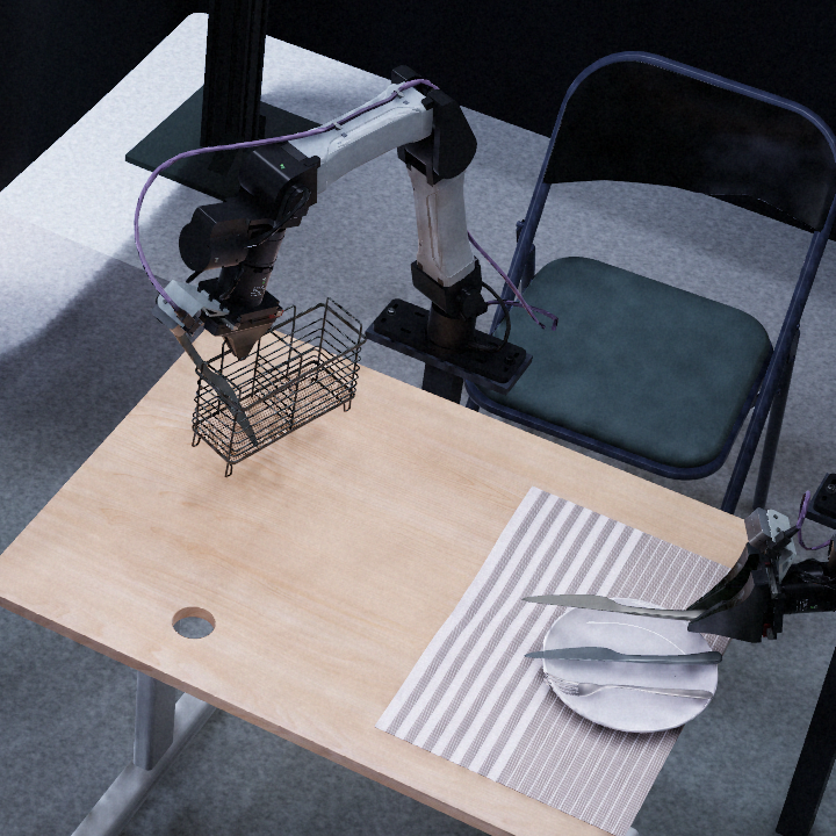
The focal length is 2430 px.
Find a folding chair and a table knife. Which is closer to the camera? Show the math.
Folding chair: pixel (626, 339), depth: about 351.7 cm
Table knife: pixel (682, 614), depth: about 279.9 cm
Depths: 279.9 < 351.7
Closer to the camera: table knife
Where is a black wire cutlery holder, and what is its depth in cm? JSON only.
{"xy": [285, 387], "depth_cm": 289.8}
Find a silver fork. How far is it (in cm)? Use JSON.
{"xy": [672, 692], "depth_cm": 276.1}
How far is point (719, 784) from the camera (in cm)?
347.9
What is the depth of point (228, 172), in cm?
447.9
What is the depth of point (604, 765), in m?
2.703
